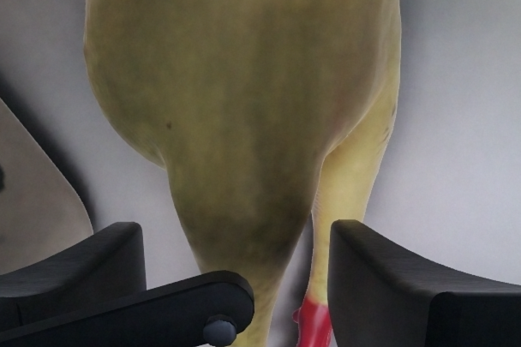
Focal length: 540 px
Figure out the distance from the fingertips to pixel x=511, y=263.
~10.2cm.
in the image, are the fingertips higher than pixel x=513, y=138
No.
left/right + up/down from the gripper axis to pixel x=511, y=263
Right: 9.1cm, down: 2.0cm.
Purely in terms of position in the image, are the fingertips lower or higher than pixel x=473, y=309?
Higher.
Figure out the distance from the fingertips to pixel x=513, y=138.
~9.5cm.
